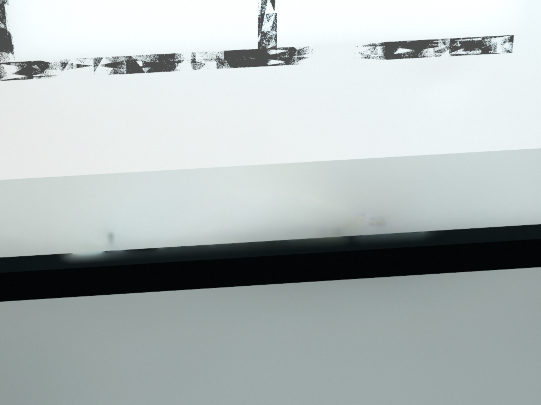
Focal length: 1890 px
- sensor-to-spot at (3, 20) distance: 2.91 metres
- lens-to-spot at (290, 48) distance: 3.00 metres
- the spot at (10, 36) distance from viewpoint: 2.93 metres
